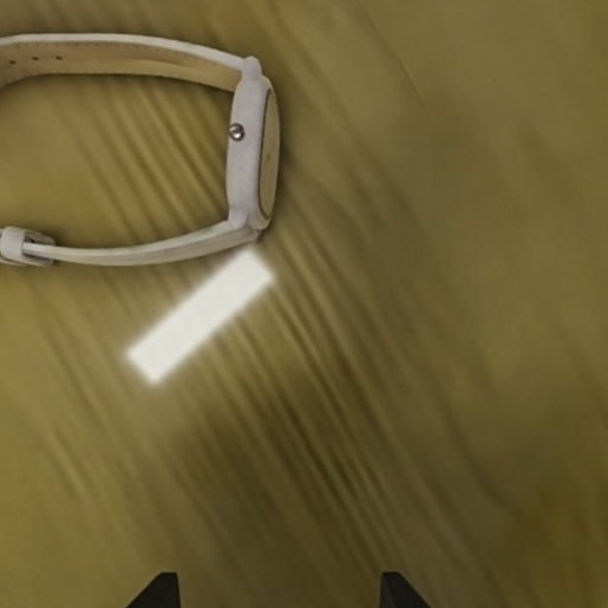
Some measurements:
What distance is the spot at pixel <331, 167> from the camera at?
16.3 cm
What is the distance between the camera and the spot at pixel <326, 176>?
16.3 cm
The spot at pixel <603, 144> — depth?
16.5 cm
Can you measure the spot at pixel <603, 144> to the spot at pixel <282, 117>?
8.8 cm
